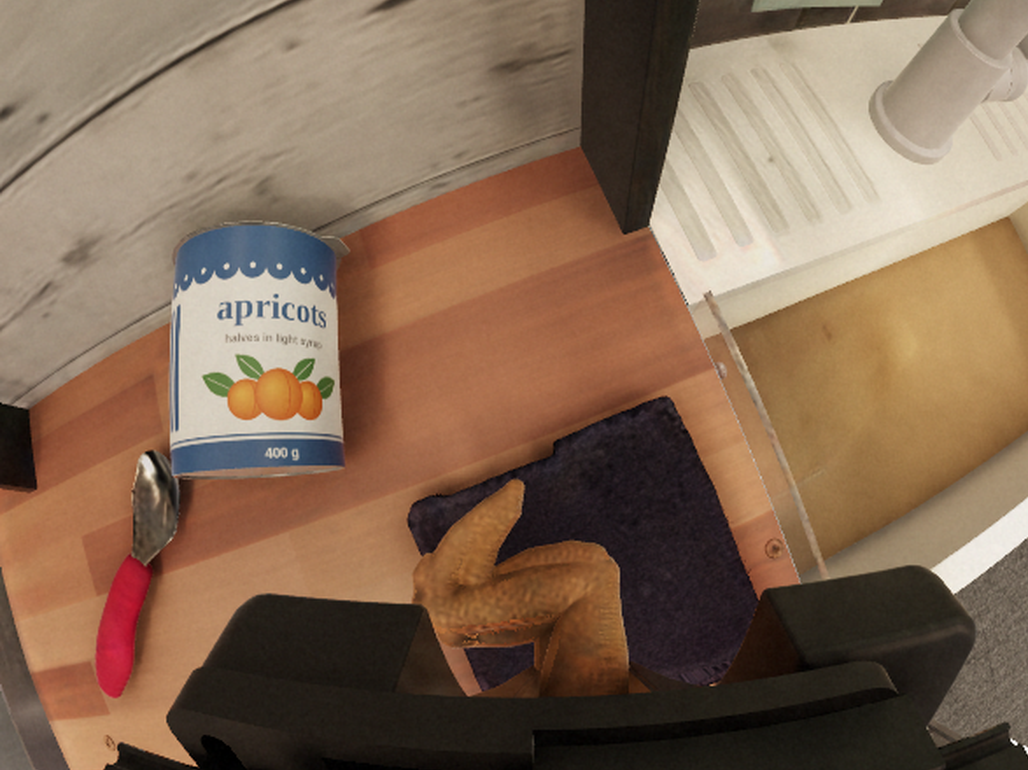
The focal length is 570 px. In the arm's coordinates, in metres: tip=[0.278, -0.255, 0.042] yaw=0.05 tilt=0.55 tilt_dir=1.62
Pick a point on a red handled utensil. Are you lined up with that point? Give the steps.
Red handled utensil: at (111, 671)
Going straight down, the gripper lands at: (577, 642)
Offset right in the image ≈ -0.208 m
Offset up in the image ≈ -0.035 m
Image right, in the arm's axes = (cos(yaw), sin(yaw)) = (cos(0.05), sin(0.05)) = (0.999, 0.050)
Image up, in the arm's axes = (-sin(yaw), cos(yaw)) = (-0.050, 0.999)
Move = offset right * image right + offset up * image up = -0.208 * (0.999, 0.050) + (-0.035) * (-0.050, 0.999) = (-0.206, -0.045) m
Target = tip + move = (0.278, -0.255) + (-0.206, -0.045) = (0.072, -0.300) m
Length of the move = sqrt((-0.206)^2 + (-0.045)^2) = 0.211 m
Lined up (within 0.02 m)? 0.211 >= 0.02, so no
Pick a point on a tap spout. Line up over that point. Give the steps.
Tap spout: at (995, 9)
Going straight down, the gripper lands at: (577, 642)
Offset right in the image ≈ 0.170 m
Offset up in the image ≈ 0.214 m
Image right, in the arm's axes = (cos(yaw), sin(yaw)) = (cos(0.05), sin(0.05)) = (0.999, 0.050)
Image up, in the arm's axes = (-sin(yaw), cos(yaw)) = (-0.050, 0.999)
Move = offset right * image right + offset up * image up = 0.170 * (0.999, 0.050) + 0.214 * (-0.050, 0.999) = (0.159, 0.222) m
Target = tip + move = (0.278, -0.255) + (0.159, 0.222) = (0.437, -0.033) m
Length of the move = sqrt(0.159^2 + 0.222^2) = 0.273 m
Lined up before the move (within 0.02 m)? 0.273 >= 0.02, so no
